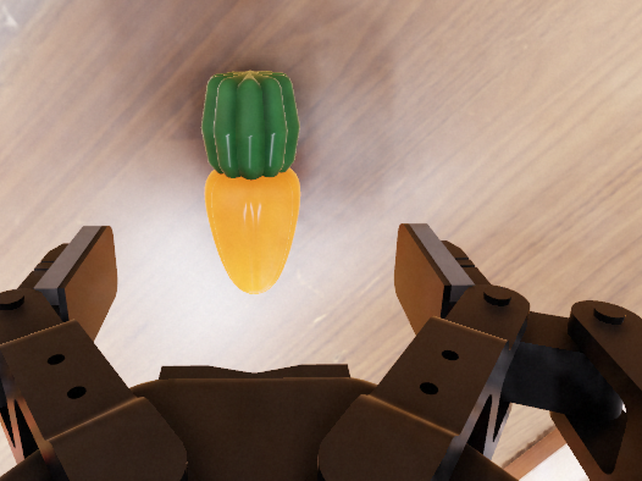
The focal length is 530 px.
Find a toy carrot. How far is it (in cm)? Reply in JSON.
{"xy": [255, 126], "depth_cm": 19.0}
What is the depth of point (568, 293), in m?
0.255
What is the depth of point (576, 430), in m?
0.098
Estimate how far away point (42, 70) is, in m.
0.220
